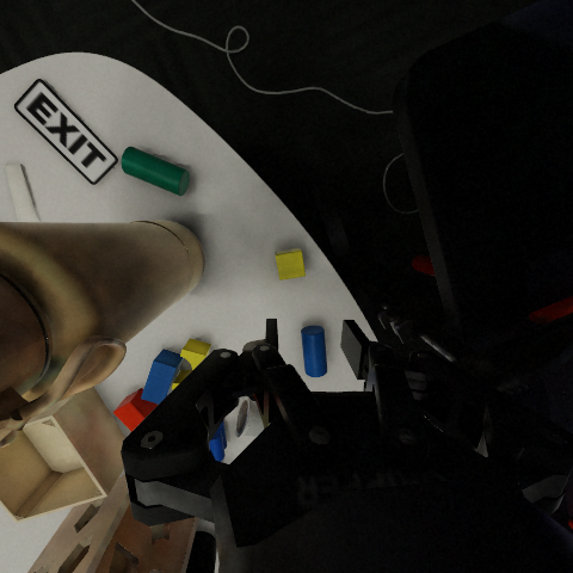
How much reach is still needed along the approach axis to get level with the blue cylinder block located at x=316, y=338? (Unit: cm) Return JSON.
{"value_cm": 11.9}
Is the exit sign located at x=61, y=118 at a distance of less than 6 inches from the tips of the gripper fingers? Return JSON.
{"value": false}
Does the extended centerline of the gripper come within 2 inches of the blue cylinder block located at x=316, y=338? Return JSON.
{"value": false}
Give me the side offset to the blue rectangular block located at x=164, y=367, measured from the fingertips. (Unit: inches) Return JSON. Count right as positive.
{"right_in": -6.3}
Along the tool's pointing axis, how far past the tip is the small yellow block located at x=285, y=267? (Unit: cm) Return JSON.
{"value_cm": 12.0}
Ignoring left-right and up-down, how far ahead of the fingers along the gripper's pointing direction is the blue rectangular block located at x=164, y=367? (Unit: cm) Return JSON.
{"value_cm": 11.8}
